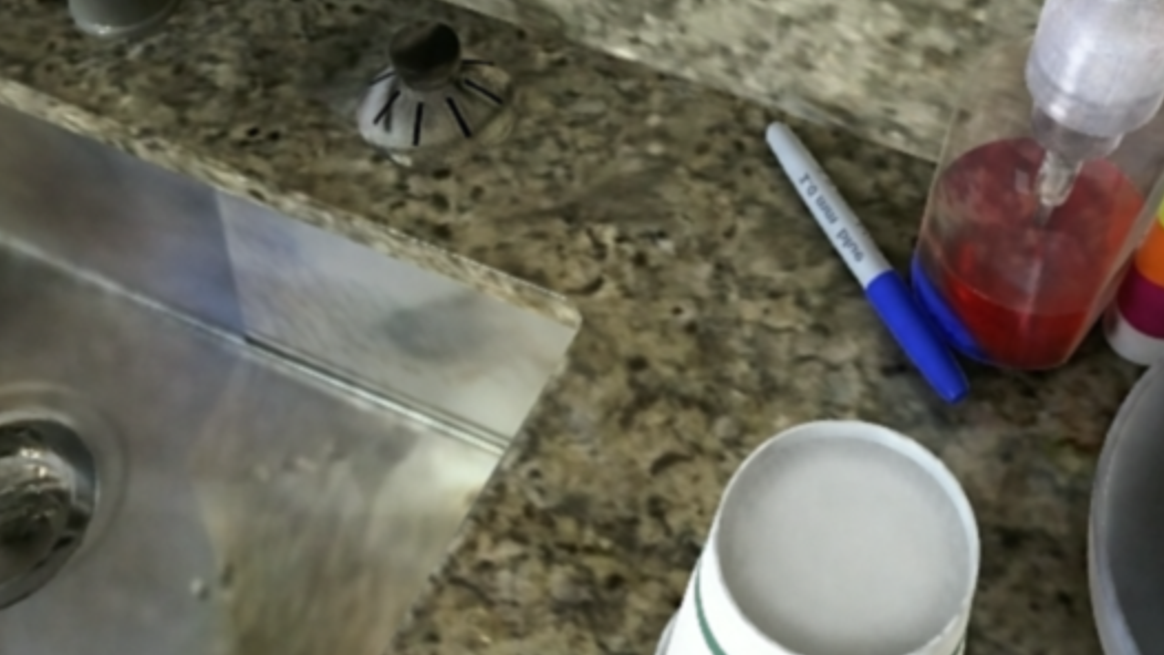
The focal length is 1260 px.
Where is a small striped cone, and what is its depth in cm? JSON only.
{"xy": [461, 87], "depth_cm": 48.1}
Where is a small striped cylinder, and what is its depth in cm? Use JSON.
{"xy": [1140, 319], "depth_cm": 41.4}
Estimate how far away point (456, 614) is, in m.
0.398
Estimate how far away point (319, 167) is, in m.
0.486
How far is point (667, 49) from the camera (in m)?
0.491
